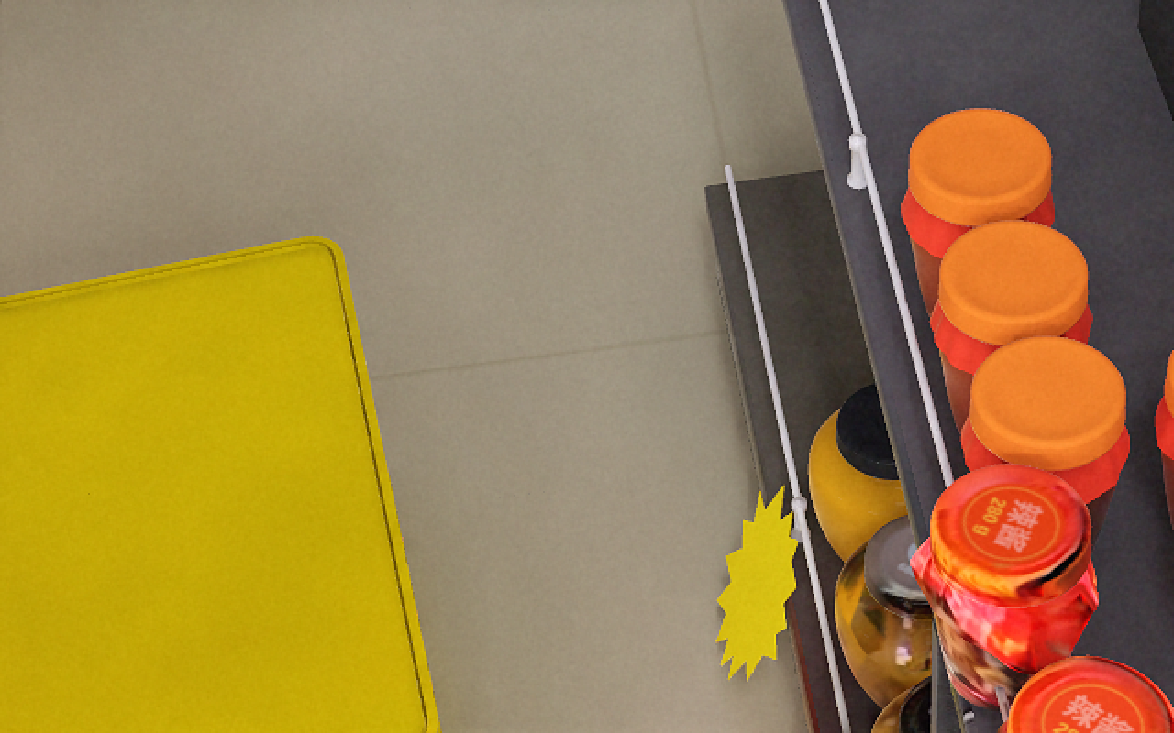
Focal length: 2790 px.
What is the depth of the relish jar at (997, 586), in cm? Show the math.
Physical size: about 9.2 cm
Endpoints: (932, 609), (1091, 554)
Size in pixels = sqrt((1091 - 932)^2 + (609 - 554)^2) = 168 px
Distance from the camera = focal length * physical size / size in pixels = 2790 * 9.2 / 168 = 152.8 cm
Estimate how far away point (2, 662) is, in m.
1.89
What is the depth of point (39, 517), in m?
1.98
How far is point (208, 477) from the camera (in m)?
1.99
